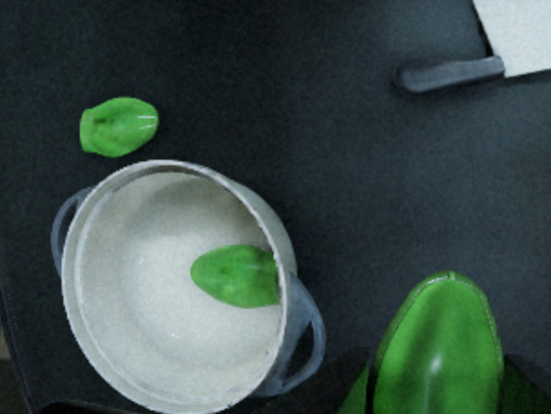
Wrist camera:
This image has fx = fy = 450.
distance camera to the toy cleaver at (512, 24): 20 cm
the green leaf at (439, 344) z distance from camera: 10 cm
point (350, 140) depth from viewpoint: 23 cm
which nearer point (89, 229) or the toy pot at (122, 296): Point (89, 229)
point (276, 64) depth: 24 cm
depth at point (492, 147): 21 cm
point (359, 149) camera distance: 23 cm
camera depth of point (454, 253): 22 cm
